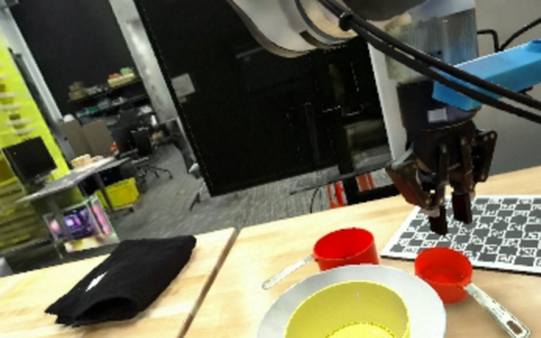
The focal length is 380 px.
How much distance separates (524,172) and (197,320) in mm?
616

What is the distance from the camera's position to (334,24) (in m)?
0.321

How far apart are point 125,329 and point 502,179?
2.254 feet

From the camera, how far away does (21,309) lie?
78.0 centimetres

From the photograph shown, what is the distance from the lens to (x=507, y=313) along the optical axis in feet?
1.213

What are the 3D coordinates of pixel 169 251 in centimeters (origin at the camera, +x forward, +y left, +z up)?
(73.1, 19.5, -16.0)

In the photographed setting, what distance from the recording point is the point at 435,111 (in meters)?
0.369

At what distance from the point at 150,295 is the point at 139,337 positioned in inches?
3.23

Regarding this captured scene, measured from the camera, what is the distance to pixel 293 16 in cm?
33.9

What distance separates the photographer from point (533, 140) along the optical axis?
81.2 centimetres

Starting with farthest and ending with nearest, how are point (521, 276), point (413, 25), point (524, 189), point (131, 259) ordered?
point (131, 259) > point (524, 189) > point (521, 276) > point (413, 25)

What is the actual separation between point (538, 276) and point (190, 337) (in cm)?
44.1

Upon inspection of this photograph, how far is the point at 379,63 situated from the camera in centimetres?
80.7

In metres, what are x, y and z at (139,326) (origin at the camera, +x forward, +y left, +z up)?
(0.583, 0.203, -0.245)

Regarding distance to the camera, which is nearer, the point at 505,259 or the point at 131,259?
the point at 505,259

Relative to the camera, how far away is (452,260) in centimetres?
45.7

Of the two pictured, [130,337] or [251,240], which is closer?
[130,337]
